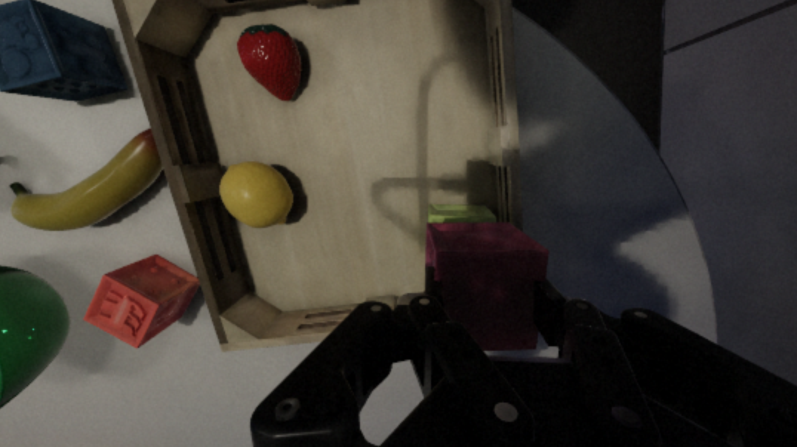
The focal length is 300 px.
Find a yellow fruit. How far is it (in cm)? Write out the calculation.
Position in the image: (271, 197)
Opposite edges: (242, 221), (270, 165)
Size in pixels = sqrt((270 - 242)^2 + (221 - 165)^2) = 63 px
Real size: about 5.2 cm
Depth = focal length * real size / size in pixels = 300 * 5.2 / 63 = 24.8 cm
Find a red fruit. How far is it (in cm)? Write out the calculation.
Position in the image: (265, 59)
Opposite edges: (254, 78), (293, 39)
Size in pixels = sqrt((293 - 254)^2 + (78 - 39)^2) = 55 px
Real size: about 4.4 cm
Depth = focal length * real size / size in pixels = 300 * 4.4 / 55 = 24.0 cm
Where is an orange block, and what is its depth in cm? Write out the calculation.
Position in the image: (165, 287)
Opposite edges: (102, 277), (179, 319)
Size in pixels = sqrt((179 - 102)^2 + (319 - 277)^2) = 88 px
Real size: about 8.4 cm
Depth = focal length * real size / size in pixels = 300 * 8.4 / 88 = 28.6 cm
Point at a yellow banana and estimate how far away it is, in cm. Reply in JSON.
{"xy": [123, 178], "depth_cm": 26.6}
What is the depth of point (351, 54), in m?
0.264
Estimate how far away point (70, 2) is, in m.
0.265
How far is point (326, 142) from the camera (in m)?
0.282
